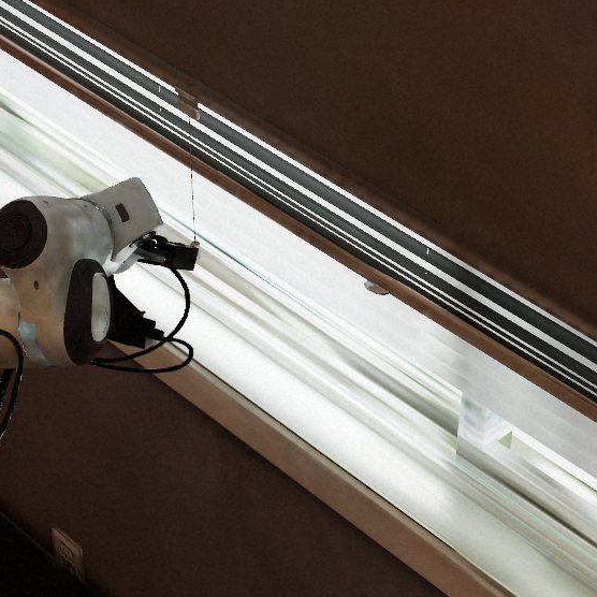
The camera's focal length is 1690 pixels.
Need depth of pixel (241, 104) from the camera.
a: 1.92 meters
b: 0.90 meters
a
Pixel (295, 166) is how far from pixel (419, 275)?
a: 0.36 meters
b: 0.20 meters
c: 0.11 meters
b
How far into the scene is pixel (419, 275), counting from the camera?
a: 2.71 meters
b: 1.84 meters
b
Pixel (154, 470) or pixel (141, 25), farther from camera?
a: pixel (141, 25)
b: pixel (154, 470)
b
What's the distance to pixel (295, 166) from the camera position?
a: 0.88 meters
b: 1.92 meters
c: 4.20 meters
b
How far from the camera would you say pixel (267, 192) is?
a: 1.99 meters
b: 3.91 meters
a
